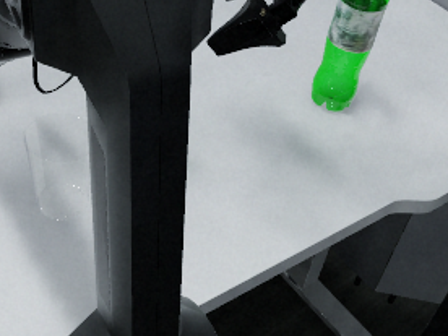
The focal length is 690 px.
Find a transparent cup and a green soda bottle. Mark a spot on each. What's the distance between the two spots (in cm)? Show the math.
Transparent cup: pixel (49, 133), depth ≈ 74.4 cm
Green soda bottle: pixel (346, 39), depth ≈ 88.7 cm
Offset in the image plane ≈ 36.7 cm
Depth offset = 88.7 − 74.4 = 14.3 cm
Total distance = √(offset in the image plane² + depth offset²) = √(36.7² + 14.3²) = 39.4 cm
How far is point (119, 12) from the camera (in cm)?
29.4
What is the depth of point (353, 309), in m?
1.666
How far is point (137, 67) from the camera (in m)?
0.297
